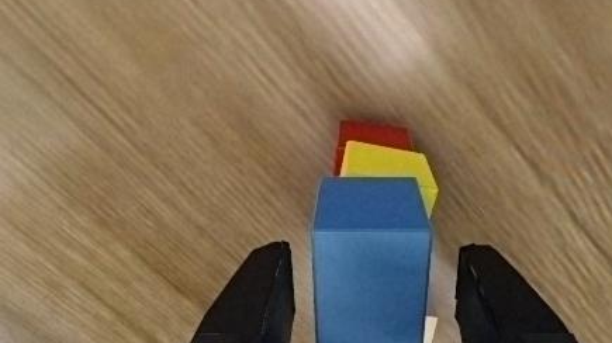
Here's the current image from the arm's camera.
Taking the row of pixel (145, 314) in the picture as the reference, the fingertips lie above it.
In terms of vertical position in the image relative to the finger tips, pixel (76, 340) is further down.
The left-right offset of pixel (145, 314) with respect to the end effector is 12.1 centimetres left.
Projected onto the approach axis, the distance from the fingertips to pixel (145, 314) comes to 6.9 centimetres.
